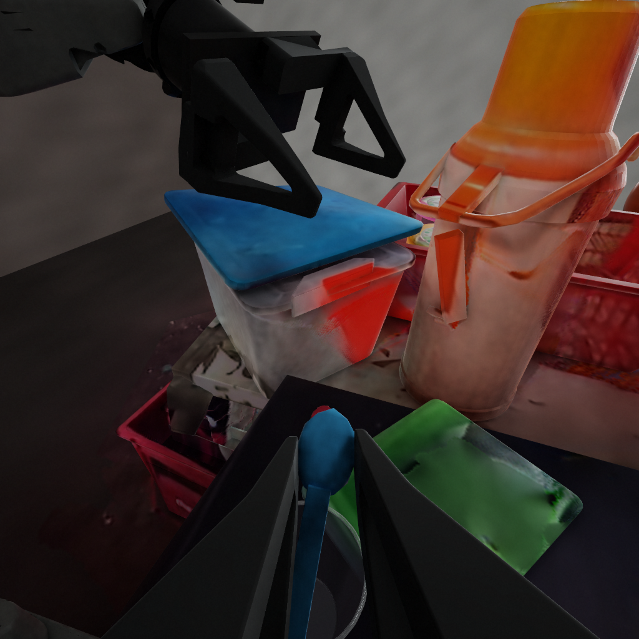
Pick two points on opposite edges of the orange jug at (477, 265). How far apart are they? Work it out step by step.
Real span ~ 32.0 cm
Edges: (410, 395), (578, 75)
Span in the image = sqrt((578 - 410)**2 + (395 - 75)**2) = 361 px
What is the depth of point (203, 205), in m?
0.416
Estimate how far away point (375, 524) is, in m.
0.072
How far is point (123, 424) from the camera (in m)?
0.789
